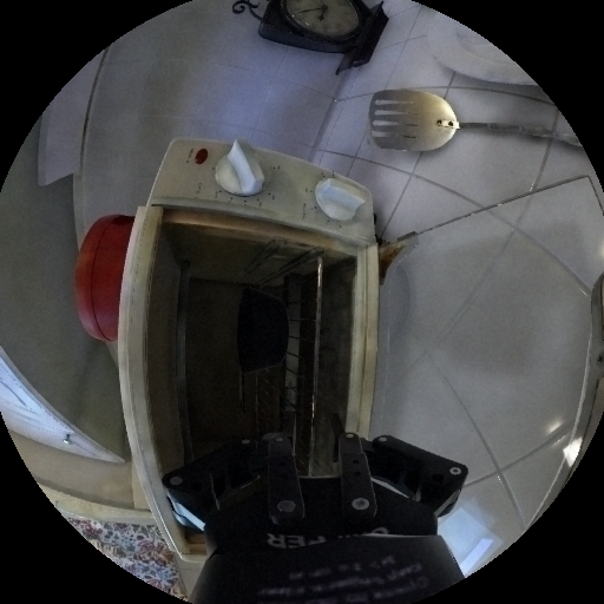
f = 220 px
(1) From the camera, how far is the fish slice at (434,135)? Tell me briefly.
Solution: 127 mm from the camera.
(2) From this vantage point, how far off is the cabinet door at (107,454)? Answer in a sentence.
Solution: The camera is 359 mm from the cabinet door at (107,454).
(3) Report the depth value at the black clock at (352,58). Tell me briefly.
Solution: Roughly 188 mm from the viewpoint.
(4) How far off is the oven rack at (313,434) from whoever took this picture? Answer in a sentence.
Solution: It's roughly 154 mm from the lens.
(5) At what distance from the camera does the point at (229,100) appear? Answer in a sentence.
Solution: The depth is 247 mm.
(6) The point at (424,135) or the point at (225,408), which one's closer? Tell me briefly.
Solution: Closer: the point at (424,135)
(7) What is the Euclidean distance between the oven rack at (313,434) and the cabinet door at (107,454)? Tell me briefly.
Solution: Approximately 712 mm.
